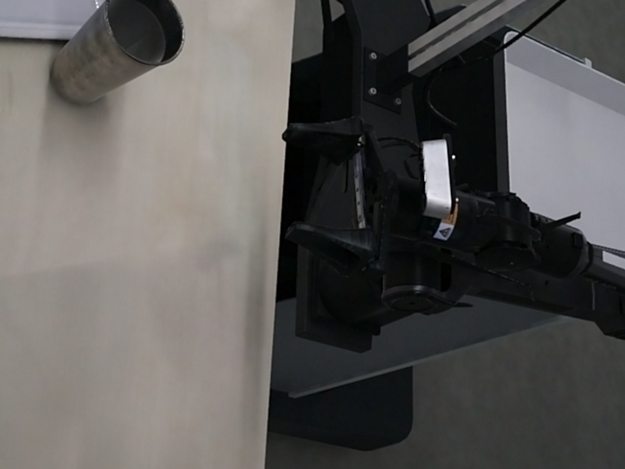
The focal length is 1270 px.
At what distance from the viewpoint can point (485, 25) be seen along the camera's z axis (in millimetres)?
1425

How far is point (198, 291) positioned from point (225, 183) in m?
0.138

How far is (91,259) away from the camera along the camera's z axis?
1303 mm

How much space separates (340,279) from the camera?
4.501 feet

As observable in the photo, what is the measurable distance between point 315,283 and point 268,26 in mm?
344

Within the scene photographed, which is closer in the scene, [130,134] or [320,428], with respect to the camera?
[130,134]

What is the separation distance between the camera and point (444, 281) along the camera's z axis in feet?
4.387

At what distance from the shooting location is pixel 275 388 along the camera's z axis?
215.4 cm

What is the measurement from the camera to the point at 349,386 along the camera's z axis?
2262 millimetres

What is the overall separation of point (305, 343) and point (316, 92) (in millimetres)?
395

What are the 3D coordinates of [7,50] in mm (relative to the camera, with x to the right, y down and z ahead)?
(-314, -190, 1312)

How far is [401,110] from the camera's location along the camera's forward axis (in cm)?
158.8

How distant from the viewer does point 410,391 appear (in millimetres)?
2345

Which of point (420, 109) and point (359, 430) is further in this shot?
point (359, 430)

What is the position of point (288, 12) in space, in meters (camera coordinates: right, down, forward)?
(-0.029, -0.276, 1.575)

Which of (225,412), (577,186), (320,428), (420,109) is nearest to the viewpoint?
(225,412)

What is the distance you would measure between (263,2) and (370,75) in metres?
0.159

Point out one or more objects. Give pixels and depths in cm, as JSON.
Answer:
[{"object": "silver metal cup", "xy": [140, 29], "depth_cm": 127.6}]
